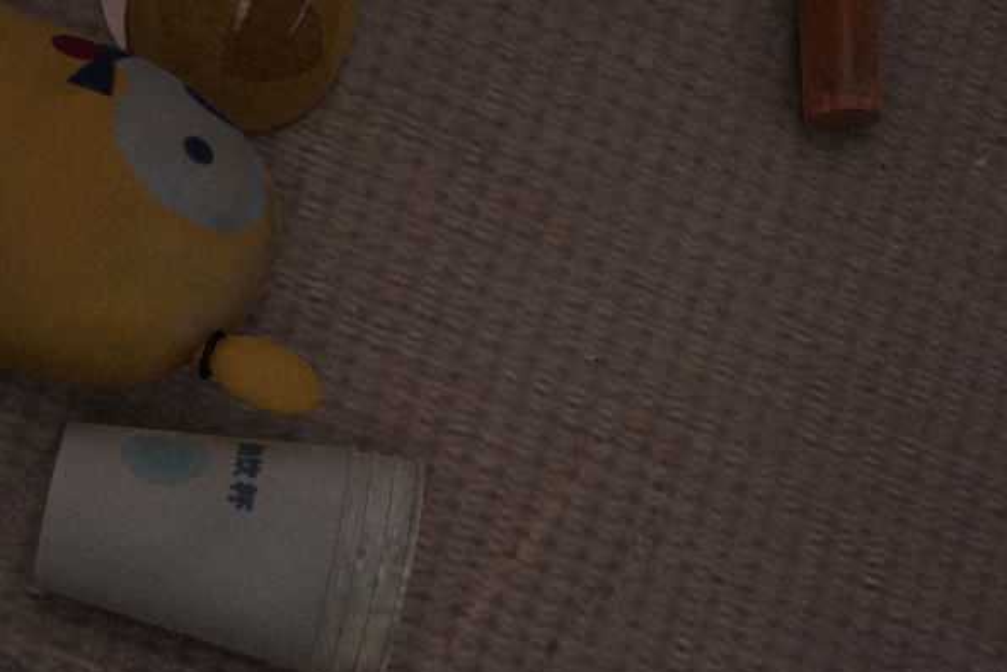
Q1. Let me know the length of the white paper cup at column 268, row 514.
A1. 8.6 cm

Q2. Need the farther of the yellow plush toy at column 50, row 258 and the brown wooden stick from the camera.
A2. The brown wooden stick

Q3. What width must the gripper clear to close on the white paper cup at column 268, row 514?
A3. 5.8 cm

